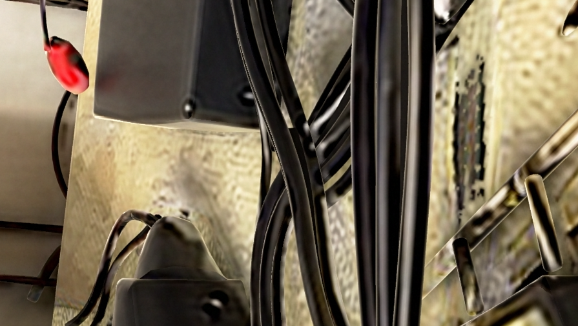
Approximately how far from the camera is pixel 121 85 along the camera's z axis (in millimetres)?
266

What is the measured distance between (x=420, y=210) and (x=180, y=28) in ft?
0.47

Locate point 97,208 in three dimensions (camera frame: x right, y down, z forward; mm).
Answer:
(-73, 17, 351)

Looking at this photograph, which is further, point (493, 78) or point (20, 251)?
point (20, 251)

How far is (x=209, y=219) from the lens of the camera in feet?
0.89

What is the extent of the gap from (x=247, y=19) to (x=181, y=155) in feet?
0.33

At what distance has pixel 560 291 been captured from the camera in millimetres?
140

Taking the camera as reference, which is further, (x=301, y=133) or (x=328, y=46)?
(x=328, y=46)

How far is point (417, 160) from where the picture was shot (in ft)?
0.34

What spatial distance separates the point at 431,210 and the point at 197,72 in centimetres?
7.4

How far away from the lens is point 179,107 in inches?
9.16

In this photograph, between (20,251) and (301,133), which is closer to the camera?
(301,133)

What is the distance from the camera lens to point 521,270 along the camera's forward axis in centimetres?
16.4

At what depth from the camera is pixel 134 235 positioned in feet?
1.04

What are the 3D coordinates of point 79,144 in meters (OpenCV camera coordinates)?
(-0.085, -0.008, 0.375)

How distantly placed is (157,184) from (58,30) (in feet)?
0.41

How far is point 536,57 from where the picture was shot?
0.541ft

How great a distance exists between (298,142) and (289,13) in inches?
2.07

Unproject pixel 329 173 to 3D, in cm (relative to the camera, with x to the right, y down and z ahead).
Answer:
(0.9, 0.2, 21.1)

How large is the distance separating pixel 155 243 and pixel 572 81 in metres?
0.13

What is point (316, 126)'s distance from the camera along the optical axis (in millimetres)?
210

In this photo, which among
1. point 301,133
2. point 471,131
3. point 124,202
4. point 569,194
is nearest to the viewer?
point 569,194

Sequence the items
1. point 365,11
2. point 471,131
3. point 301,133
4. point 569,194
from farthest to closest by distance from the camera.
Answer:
point 301,133
point 471,131
point 569,194
point 365,11
